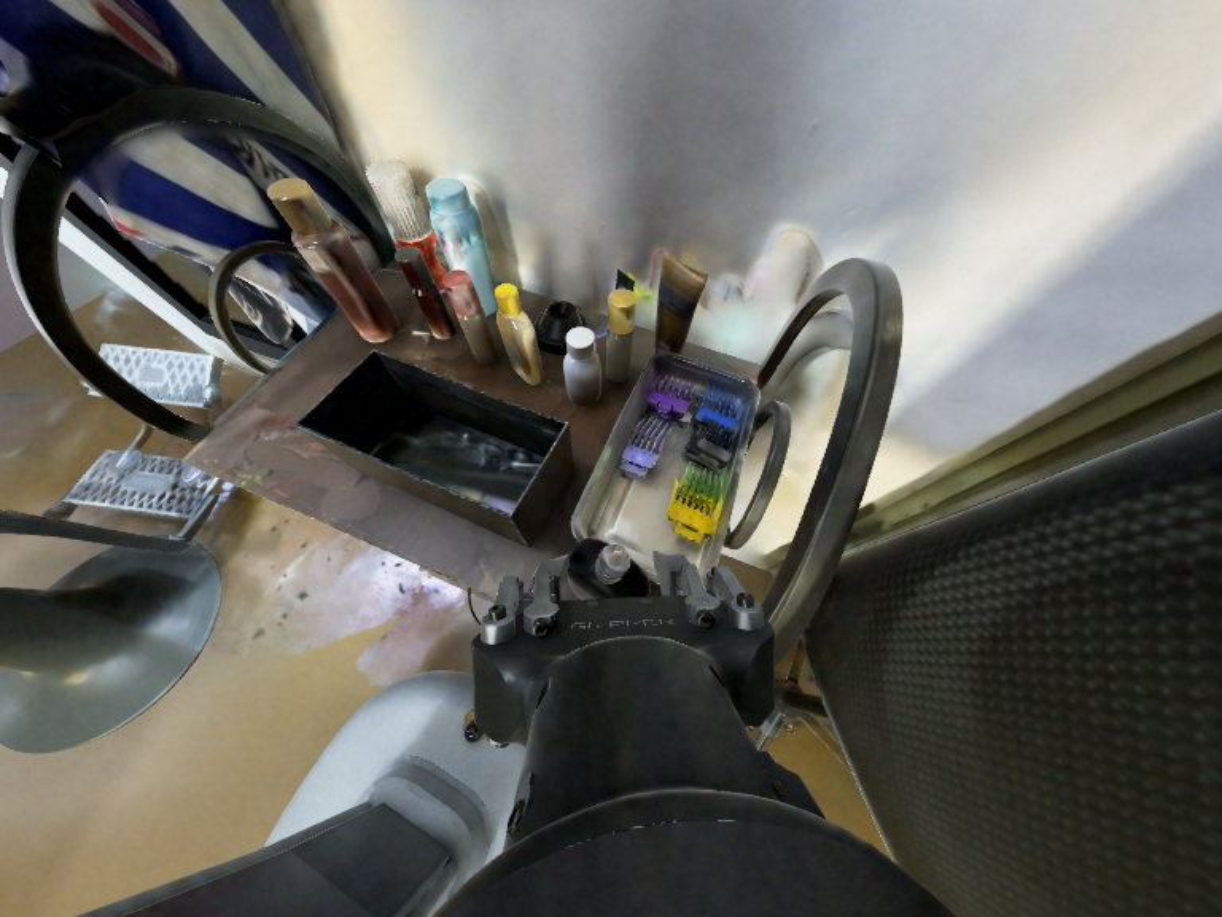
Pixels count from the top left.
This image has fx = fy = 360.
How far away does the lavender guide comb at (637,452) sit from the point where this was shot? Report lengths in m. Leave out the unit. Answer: 0.395
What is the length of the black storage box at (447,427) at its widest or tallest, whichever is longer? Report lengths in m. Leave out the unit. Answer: 0.245
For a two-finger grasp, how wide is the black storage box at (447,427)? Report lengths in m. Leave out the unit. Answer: 0.126
